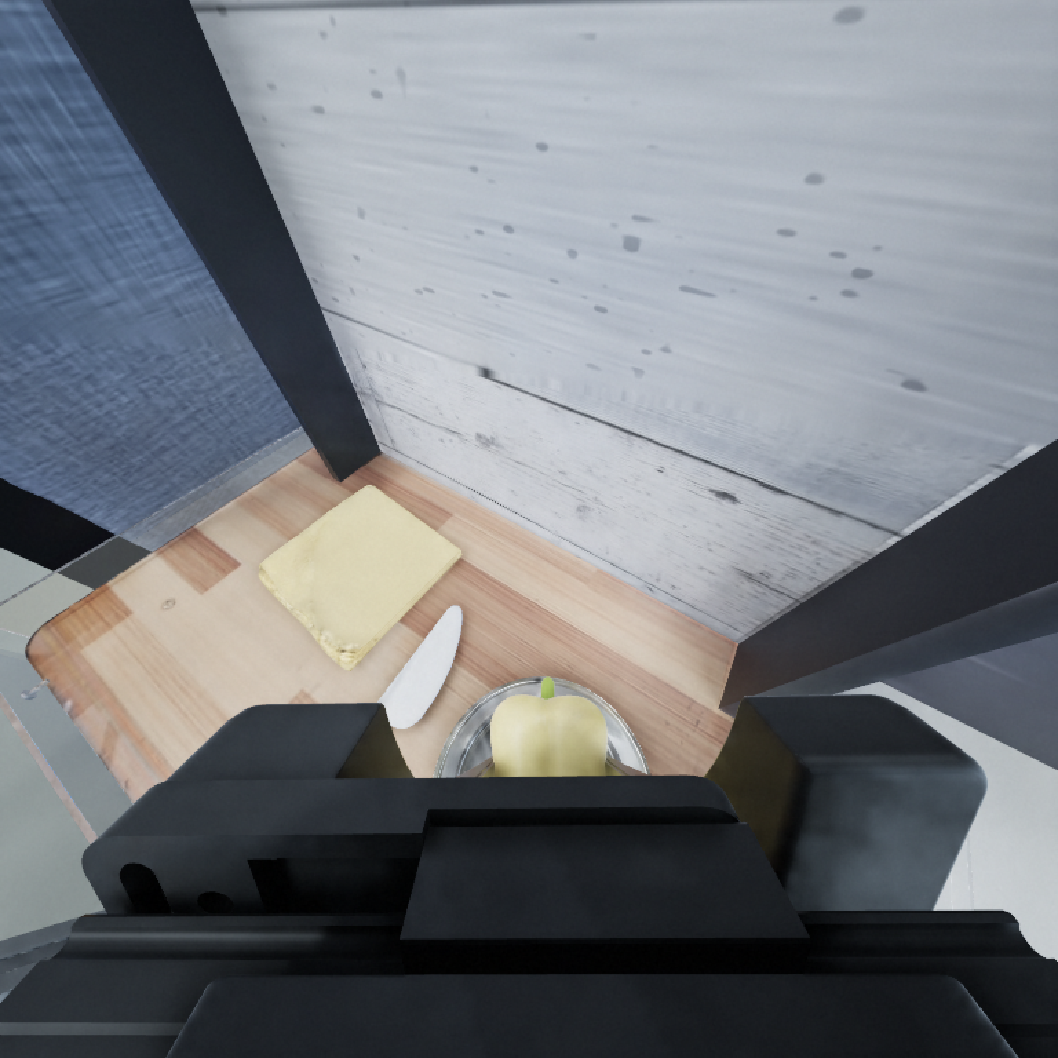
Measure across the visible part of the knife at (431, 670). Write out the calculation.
Real span ≈ 2.5 cm
Endpoints: (412, 656), (444, 680)
Apparent span = sqrt((444 - 412)^2 + (680 - 656)^2) = 40 px
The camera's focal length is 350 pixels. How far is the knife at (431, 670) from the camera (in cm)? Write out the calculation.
Distance from the camera = focal length * real span / apparent span = 350 * 2.5 / 40 = 21.9 cm
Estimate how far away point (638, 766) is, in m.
0.165
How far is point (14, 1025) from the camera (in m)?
0.025
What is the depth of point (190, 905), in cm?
3.3
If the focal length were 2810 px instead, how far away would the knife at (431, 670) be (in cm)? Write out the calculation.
Distance from the camera = focal length * real span / apparent span = 2810 * 2.5 / 40 = 175.6 cm
